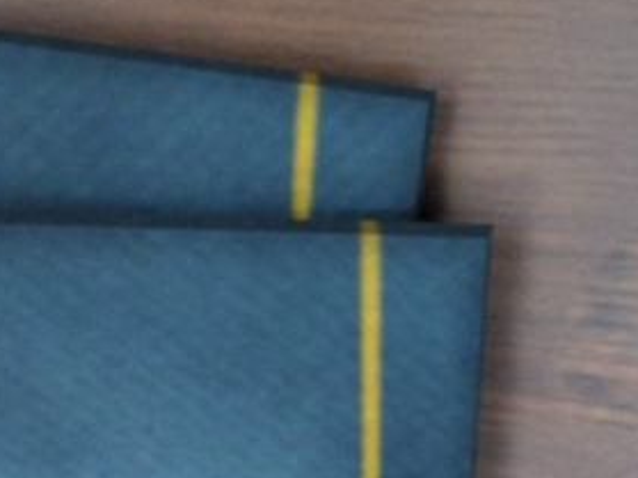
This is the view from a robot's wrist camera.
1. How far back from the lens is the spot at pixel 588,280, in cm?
approx. 10.6 cm
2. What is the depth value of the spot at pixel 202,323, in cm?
approx. 9.8 cm
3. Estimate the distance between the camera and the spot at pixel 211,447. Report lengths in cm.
approx. 10.5 cm
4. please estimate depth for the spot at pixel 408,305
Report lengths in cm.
approx. 9.7 cm
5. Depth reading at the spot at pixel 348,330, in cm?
approx. 9.8 cm
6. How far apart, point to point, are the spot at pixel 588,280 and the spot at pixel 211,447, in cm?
approx. 6.1 cm
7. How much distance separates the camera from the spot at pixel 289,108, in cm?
approx. 9.2 cm
